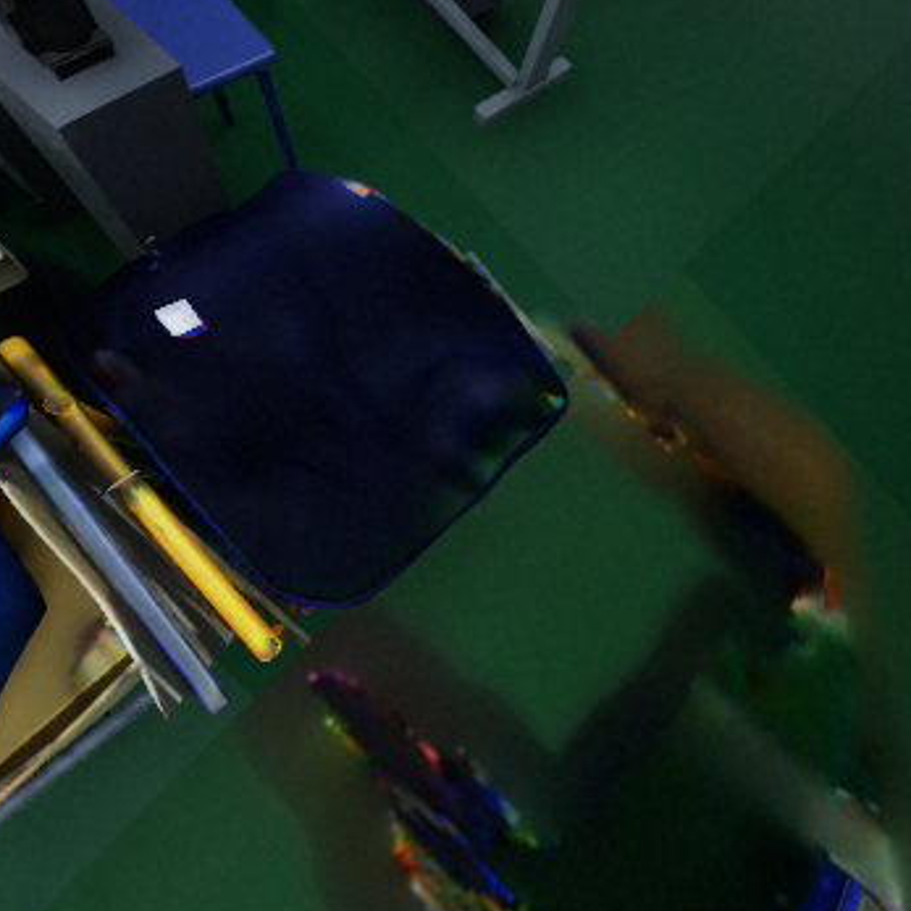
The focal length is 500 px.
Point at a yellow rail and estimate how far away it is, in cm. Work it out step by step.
Pixel: (148, 508)
Opposite edges: (4, 341), (288, 634)
Apparent size = sqrt((288 - 4)^2 + (634 - 341)^2) = 408 px
Actual size: about 40.5 cm
Distance from the camera = focal length * actual size / apparent size = 500 * 40.5 / 408 = 49.6 cm
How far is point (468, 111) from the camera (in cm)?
151.2
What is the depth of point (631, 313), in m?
1.506
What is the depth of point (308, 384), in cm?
64.2
